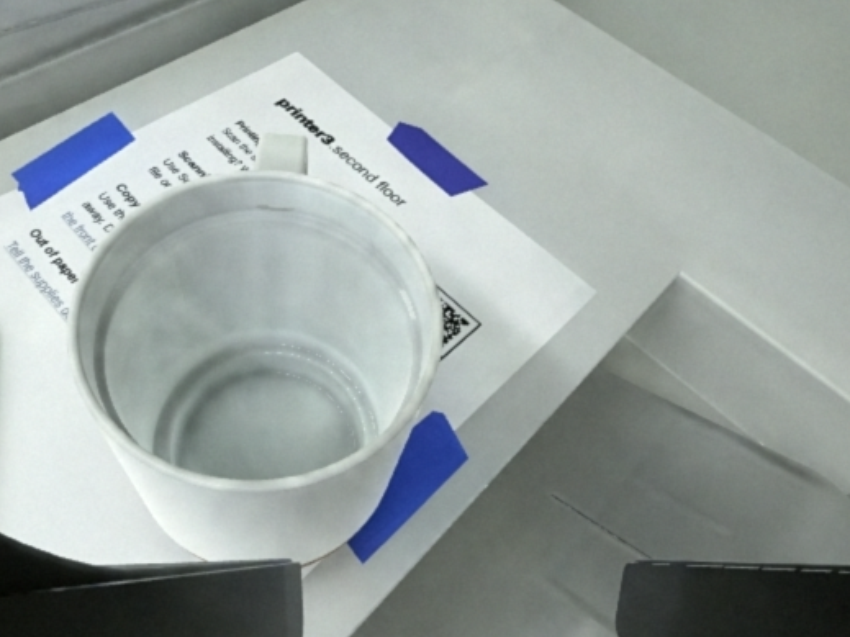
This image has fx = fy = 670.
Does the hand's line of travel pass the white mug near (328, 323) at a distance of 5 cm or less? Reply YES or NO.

YES

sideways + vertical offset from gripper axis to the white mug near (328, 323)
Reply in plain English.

The in-plane displacement from the gripper axis to the white mug near (328, 323) amounts to 2.8 cm to the left and 2.2 cm down.

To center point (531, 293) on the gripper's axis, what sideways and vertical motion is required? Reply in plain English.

The alignment correction needed for point (531, 293) in the gripper frame is 6.2 cm to the right and 4.2 cm down.

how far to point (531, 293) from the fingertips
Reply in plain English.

I'd put it at 23.3 cm.

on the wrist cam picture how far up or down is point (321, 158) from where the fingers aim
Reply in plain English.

Approximately 1.3 cm up.

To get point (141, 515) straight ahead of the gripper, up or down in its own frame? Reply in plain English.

In the gripper's own frame, the vertical direction toward point (141, 515) is down.

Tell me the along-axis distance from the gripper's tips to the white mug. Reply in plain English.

14.2 cm from the fingertips.

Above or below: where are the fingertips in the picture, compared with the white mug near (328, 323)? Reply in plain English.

In the picture, the fingertips are below the white mug near (328, 323).

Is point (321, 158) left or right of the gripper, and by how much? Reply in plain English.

3.9 cm to the left to line up with point (321, 158).

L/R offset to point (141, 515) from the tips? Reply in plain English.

Close to 9.5 cm to the left.

